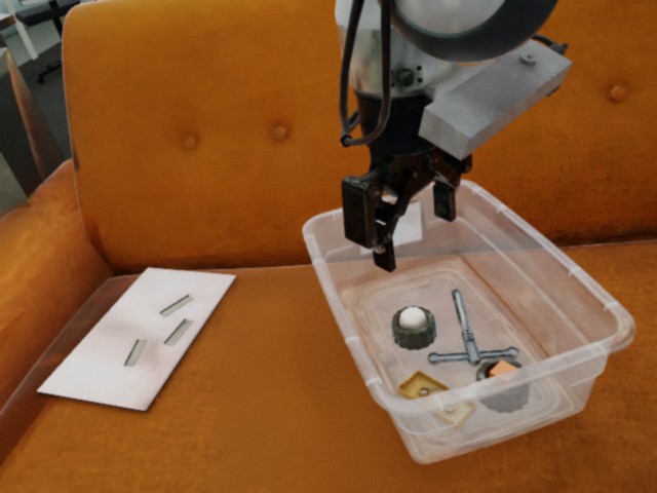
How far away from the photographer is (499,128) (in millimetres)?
368

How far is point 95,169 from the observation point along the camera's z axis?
1.005 meters

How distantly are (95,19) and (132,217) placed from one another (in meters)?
0.368

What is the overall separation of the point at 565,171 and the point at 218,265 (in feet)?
2.066

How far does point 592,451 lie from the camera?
575 mm

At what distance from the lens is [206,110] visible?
0.946 m

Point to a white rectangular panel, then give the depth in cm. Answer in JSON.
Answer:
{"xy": [76, 379], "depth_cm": 78.6}

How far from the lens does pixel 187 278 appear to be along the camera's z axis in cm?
96.4

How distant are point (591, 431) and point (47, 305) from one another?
2.722ft

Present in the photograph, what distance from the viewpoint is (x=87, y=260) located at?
1.022 metres

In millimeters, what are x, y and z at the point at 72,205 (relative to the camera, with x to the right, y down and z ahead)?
(-502, -79, 1060)

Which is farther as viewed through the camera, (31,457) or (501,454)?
(31,457)

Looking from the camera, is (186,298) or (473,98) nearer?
(473,98)

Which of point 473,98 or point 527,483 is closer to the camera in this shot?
point 473,98

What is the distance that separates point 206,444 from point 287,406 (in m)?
0.109

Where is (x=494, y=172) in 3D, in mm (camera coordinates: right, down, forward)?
(263, -118, 860)

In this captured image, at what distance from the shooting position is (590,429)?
59.4 cm

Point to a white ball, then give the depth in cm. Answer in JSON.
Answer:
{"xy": [414, 323], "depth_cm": 72.0}

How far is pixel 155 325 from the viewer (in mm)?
868
